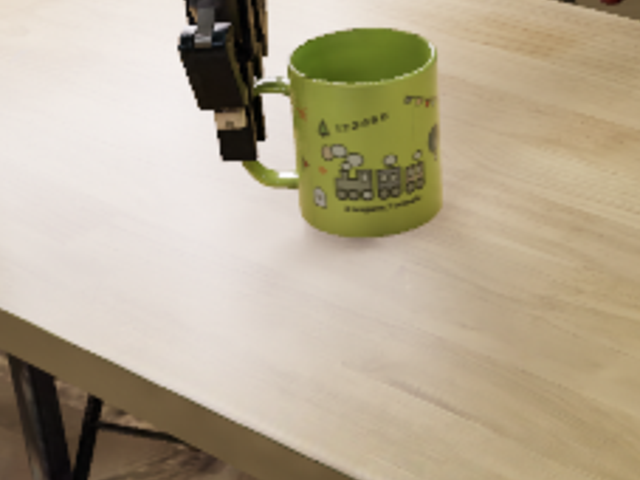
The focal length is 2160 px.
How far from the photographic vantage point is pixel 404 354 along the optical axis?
1.117m

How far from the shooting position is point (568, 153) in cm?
130.7

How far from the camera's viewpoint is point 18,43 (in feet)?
5.168

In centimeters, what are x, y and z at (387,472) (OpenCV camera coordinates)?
(3.2, 11.0, 102.2)

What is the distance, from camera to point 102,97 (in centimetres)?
146.7

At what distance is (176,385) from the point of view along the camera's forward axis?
111.6 centimetres

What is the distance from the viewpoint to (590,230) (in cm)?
121.6

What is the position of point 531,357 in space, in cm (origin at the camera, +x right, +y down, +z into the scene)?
(10.8, 6.0, 110.1)

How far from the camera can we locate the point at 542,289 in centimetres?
116.2

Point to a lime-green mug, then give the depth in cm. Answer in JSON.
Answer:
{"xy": [342, 122], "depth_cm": 120.1}

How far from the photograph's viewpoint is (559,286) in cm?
116.2

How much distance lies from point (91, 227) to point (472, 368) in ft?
0.977

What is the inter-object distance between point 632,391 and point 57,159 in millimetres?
473
